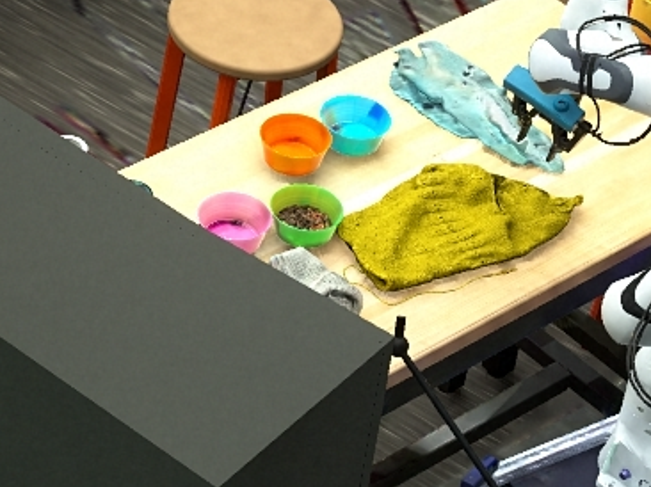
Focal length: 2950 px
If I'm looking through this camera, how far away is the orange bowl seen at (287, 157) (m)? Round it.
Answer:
4.7
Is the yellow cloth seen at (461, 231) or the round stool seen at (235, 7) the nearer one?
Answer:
yellow cloth
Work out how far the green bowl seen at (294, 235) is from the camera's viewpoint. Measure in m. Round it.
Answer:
4.6
